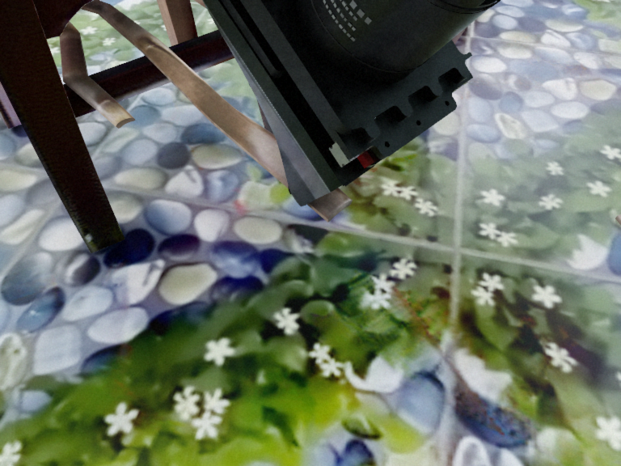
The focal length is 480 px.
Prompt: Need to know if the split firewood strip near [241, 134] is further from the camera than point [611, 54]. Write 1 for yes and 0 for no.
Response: 0

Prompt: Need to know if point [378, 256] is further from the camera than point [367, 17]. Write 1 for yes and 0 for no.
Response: 1

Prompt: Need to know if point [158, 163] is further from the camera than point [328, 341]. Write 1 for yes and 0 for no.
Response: 1

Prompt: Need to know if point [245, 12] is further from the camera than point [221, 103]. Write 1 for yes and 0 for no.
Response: 0

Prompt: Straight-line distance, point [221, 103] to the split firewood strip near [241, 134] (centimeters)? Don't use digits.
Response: Three centimetres

